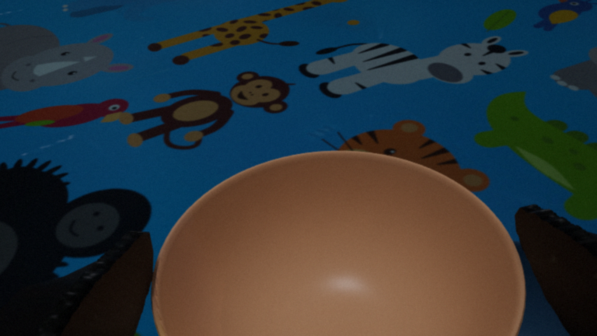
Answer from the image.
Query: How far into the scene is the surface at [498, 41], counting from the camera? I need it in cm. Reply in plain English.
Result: In camera coordinates, the surface at [498, 41] has a depth of 49.1 cm.
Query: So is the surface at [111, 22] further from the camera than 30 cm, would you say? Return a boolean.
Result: True
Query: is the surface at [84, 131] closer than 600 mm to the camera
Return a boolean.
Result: True
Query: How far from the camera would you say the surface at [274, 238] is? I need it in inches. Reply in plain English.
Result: In this image, the depth of the surface at [274, 238] is roughly 6.3 in.
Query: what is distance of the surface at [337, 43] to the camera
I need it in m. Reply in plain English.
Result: The range from the camera to the surface at [337, 43] is 0.505 m.
